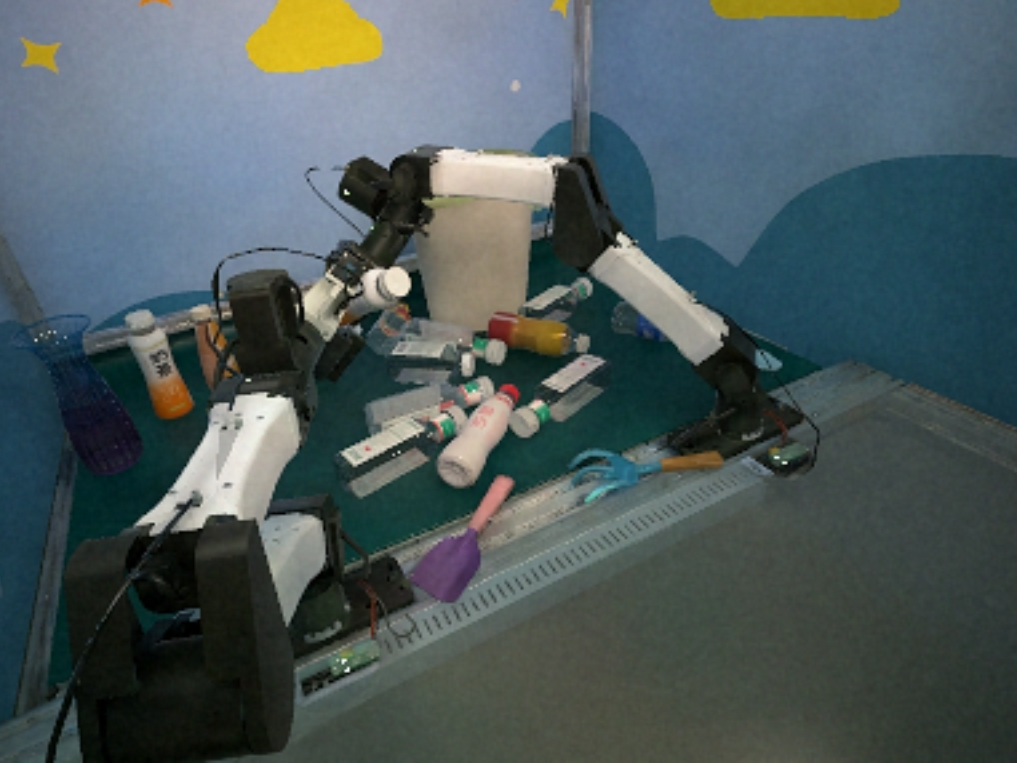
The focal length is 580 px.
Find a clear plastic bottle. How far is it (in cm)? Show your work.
Location: (375, 473)
Edges: (336, 482), (456, 423)
Apparent size = sqrt((456 - 336)**2 + (482 - 423)**2) = 134 px
Physical size ~ 18.7 cm
Depth = focal length * physical size / apparent size = 580 * 18.7 / 134 = 80.9 cm
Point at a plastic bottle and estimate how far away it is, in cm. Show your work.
Location: (158, 366)
Edges: (143, 328), (178, 418)
Apparent size = sqrt((178 - 143)**2 + (418 - 328)**2) = 97 px
Physical size ~ 16.3 cm
Depth = focal length * physical size / apparent size = 580 * 16.3 / 97 = 97.5 cm
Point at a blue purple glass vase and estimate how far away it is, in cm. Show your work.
Location: (102, 414)
Edges: (42, 320), (131, 464)
Apparent size = sqrt((131 - 42)**2 + (464 - 320)**2) = 169 px
Physical size ~ 23.3 cm
Depth = focal length * physical size / apparent size = 580 * 23.3 / 169 = 80.0 cm
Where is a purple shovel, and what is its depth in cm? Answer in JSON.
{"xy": [439, 572], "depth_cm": 64.6}
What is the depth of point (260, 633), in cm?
29.6
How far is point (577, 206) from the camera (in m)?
0.709
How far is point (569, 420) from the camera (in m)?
0.882
